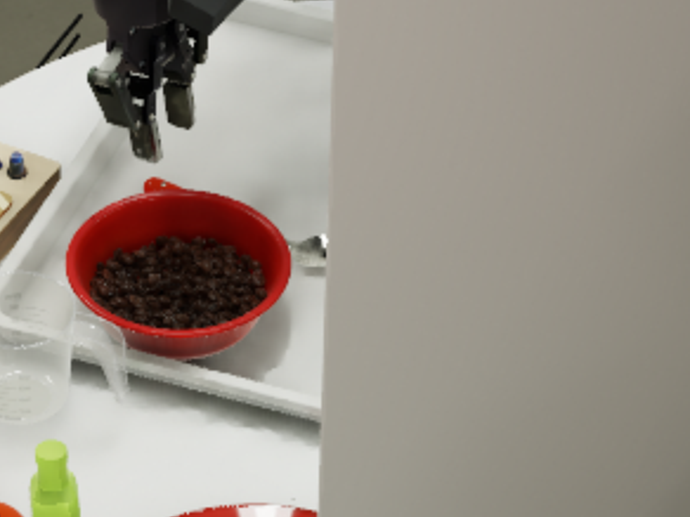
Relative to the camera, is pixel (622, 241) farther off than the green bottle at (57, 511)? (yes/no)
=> No.
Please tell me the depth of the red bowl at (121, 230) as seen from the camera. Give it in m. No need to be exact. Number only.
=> 2.8
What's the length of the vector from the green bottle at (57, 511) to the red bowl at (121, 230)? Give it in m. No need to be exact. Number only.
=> 0.3
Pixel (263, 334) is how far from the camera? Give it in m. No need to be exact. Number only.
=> 2.7
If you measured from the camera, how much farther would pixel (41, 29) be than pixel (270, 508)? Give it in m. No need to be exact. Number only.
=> 1.7
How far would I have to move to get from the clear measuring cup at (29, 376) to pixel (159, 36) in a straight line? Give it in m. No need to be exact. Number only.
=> 0.3
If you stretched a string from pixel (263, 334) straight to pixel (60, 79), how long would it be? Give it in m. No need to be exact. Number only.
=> 0.3
